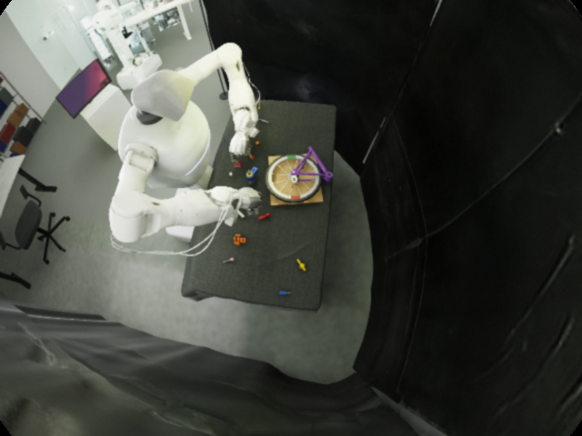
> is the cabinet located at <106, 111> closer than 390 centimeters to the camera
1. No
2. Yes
2
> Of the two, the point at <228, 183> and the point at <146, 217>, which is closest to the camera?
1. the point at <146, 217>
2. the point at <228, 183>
1
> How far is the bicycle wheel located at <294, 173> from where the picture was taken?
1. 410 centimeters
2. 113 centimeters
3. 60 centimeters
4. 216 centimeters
2
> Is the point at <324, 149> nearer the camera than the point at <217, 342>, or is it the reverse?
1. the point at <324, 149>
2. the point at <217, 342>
1
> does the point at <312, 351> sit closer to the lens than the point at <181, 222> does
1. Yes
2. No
2
